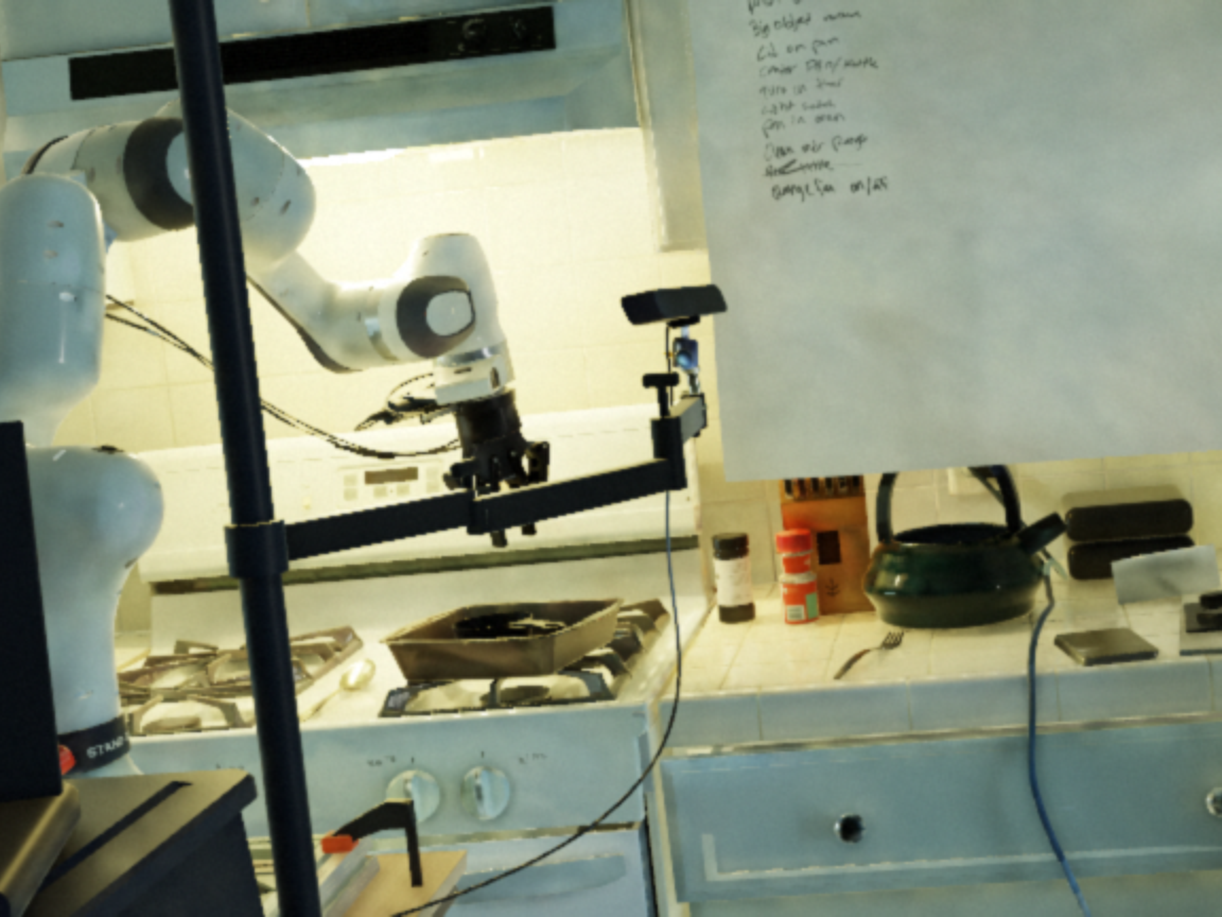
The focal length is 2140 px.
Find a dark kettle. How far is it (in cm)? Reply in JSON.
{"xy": [904, 578], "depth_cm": 243.7}
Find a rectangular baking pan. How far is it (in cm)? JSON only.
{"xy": [465, 661], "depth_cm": 229.4}
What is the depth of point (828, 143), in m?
2.430
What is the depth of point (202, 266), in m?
1.598
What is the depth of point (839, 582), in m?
2.590
